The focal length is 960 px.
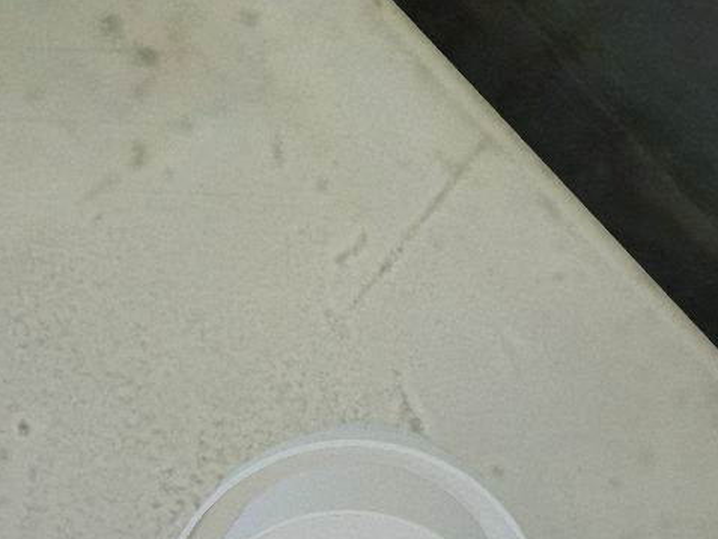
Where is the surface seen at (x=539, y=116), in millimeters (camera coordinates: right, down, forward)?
(135, -114, 716)

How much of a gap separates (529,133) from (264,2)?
618mm

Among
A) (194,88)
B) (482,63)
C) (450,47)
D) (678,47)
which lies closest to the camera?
(194,88)

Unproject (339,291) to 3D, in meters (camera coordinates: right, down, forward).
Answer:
(-0.004, 0.005, 0.219)

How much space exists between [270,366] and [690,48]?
0.235 metres

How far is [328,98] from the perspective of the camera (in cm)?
21.6

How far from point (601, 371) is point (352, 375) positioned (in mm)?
57

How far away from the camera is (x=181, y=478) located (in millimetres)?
224

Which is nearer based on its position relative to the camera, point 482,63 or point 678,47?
point 678,47

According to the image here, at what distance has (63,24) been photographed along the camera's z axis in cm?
21.7

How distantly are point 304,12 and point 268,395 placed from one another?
0.283 feet

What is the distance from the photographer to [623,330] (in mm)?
216

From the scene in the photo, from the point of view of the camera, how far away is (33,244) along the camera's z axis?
221mm

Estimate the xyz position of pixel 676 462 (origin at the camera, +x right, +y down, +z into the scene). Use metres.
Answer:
(0.074, 0.045, 0.217)

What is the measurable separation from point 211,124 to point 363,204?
0.038 metres

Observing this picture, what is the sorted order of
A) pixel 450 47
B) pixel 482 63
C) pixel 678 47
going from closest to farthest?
pixel 678 47
pixel 482 63
pixel 450 47

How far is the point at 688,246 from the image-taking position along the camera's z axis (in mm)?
632

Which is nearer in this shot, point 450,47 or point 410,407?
point 410,407

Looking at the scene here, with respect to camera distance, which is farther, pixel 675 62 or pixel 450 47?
pixel 450 47

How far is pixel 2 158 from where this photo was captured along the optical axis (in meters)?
0.220

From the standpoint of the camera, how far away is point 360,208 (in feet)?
0.712

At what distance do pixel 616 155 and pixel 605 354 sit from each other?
0.412 metres

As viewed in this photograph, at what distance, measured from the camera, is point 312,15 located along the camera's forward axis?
215mm
